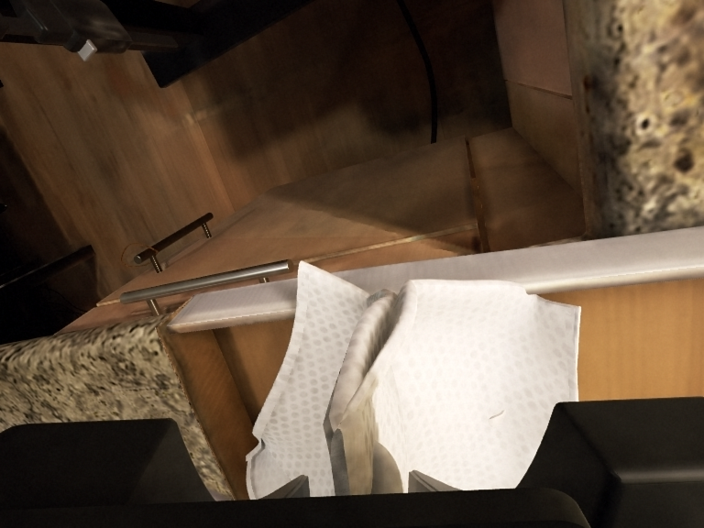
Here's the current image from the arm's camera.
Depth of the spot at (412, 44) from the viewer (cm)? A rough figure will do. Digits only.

96

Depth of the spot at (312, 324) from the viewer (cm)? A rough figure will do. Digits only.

23

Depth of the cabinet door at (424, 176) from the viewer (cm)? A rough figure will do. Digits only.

65

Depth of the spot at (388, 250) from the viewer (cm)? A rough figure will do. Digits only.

41

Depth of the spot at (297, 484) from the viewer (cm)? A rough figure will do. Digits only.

13

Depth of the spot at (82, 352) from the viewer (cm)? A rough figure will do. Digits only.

34

